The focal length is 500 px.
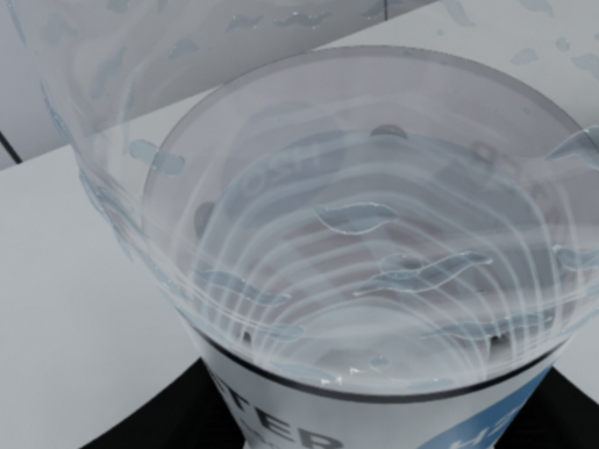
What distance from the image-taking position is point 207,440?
9.4 cm

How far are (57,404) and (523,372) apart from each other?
11.30 inches

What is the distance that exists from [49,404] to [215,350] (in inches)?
10.63

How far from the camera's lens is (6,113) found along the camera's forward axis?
0.42 meters

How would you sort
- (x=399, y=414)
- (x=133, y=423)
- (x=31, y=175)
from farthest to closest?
(x=31, y=175)
(x=133, y=423)
(x=399, y=414)

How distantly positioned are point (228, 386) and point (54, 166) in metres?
0.41

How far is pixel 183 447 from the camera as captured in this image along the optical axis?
3.22 inches

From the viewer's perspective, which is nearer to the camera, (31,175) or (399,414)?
(399,414)

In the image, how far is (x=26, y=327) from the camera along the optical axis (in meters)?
0.32

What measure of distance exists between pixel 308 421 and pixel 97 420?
250 millimetres

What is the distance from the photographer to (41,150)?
17.84 inches

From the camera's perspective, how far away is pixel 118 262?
1.125 feet

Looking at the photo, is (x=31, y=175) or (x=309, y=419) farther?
(x=31, y=175)

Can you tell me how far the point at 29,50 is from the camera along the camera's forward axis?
407mm

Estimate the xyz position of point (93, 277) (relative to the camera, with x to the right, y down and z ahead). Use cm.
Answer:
(-13.1, 3.4, 33.7)

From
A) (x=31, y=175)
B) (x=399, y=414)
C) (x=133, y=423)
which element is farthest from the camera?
(x=31, y=175)

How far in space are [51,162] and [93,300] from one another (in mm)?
160

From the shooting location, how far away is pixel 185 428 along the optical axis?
0.09 metres

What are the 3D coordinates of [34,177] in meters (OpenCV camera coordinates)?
(-0.206, -0.037, 0.418)

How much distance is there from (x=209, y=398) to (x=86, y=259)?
282 mm

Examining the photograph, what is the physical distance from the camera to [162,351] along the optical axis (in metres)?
0.29

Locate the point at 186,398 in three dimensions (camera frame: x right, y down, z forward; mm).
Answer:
(-20, 32, 93)
